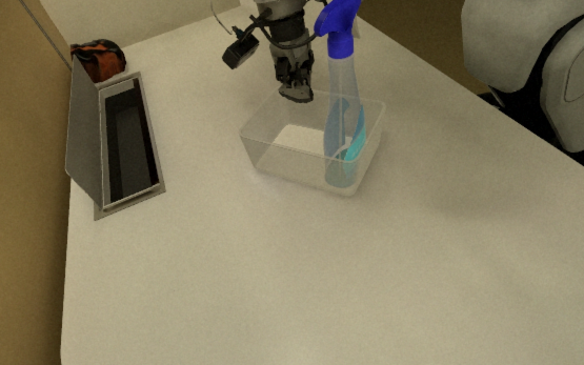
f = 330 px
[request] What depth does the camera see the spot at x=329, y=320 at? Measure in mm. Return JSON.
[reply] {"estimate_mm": 427}
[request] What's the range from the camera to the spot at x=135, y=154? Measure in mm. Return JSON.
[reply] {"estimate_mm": 824}
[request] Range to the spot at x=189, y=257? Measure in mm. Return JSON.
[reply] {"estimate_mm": 516}
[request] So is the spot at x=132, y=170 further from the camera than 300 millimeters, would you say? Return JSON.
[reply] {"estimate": true}
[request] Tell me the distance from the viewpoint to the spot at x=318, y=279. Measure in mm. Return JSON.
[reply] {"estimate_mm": 464}
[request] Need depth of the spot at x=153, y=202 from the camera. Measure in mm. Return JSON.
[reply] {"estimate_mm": 602}
